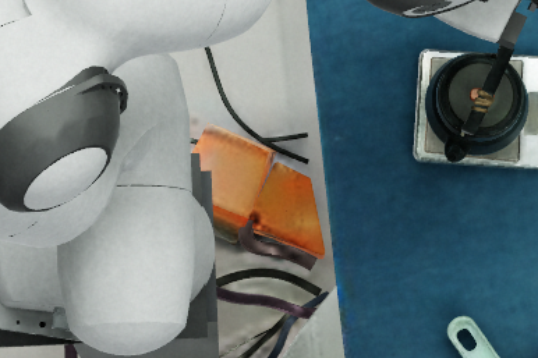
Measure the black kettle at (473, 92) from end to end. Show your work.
Physical size ≈ 9.7 cm
Edge pixels: (461, 54), (492, 153)
Size in the image = sqrt((492 - 461)^2 + (153 - 54)^2) = 104 px
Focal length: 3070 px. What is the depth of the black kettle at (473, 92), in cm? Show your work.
Distance from the camera = focal length * physical size / size in the image = 3070 * 9.7 / 104 = 286.3 cm
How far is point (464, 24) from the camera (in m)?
2.47
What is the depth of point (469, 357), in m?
2.79
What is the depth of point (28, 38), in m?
2.12
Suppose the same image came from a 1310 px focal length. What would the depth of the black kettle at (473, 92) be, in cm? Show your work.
Distance from the camera = focal length * physical size / size in the image = 1310 * 9.7 / 104 = 122.2 cm
